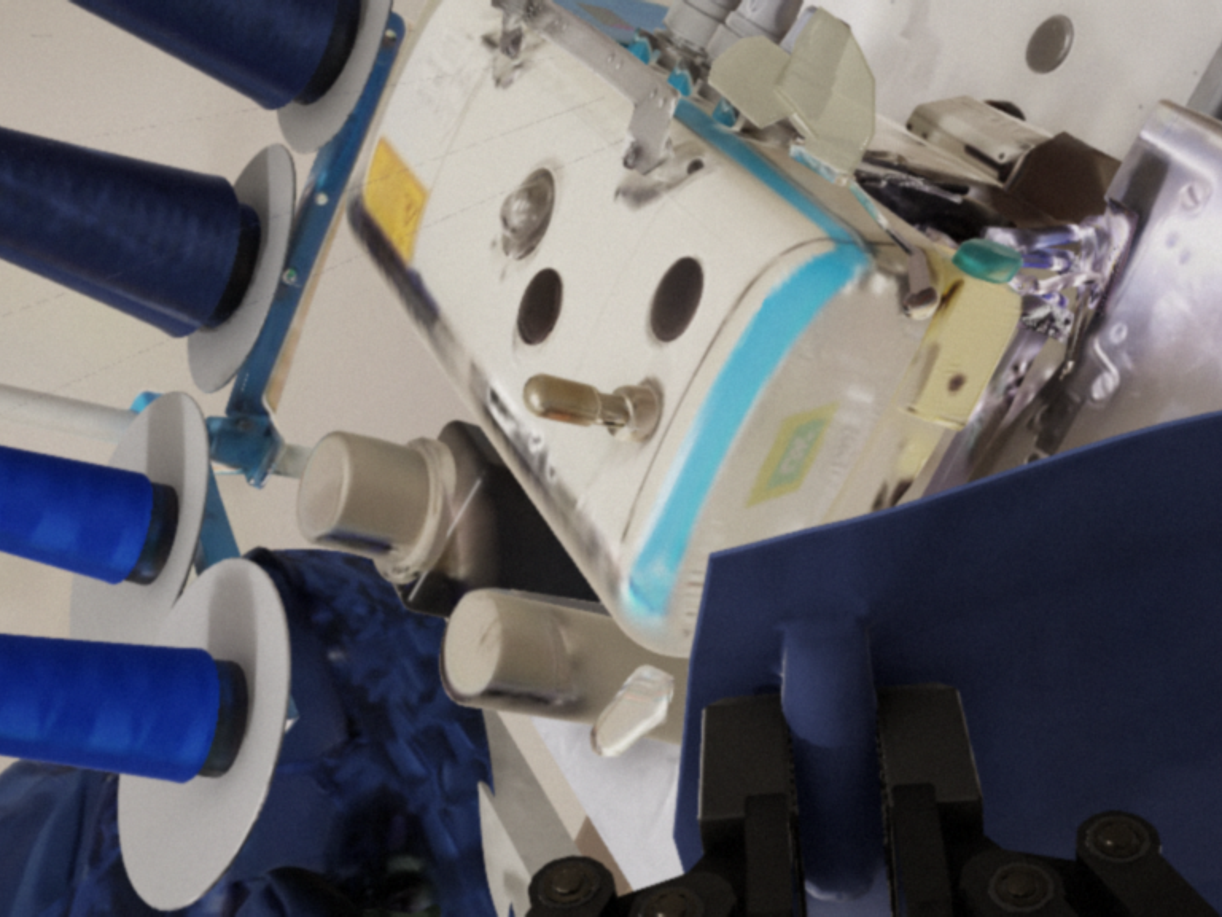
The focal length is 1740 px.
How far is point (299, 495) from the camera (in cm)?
62.1
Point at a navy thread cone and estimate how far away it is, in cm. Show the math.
Position in the image: (97, 223)
Endpoints: (88, 297), (120, 154)
Size in pixels = √((120 - 88)² + (297 - 154)²) = 147 px
True size ≈ 6.9 cm
Depth = focal length × true size / size in pixels = 1740 × 6.9 / 147 = 81.7 cm
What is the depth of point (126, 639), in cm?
77.9
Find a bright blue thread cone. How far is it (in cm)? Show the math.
Position in the image: (51, 497)
Endpoints: (56, 568), (77, 460)
Size in pixels = √((77 - 56)² + (568 - 460)²) = 110 px
True size ≈ 4.7 cm
Depth = focal length × true size / size in pixels = 1740 × 4.7 / 110 = 74.3 cm
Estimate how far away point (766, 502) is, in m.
0.46
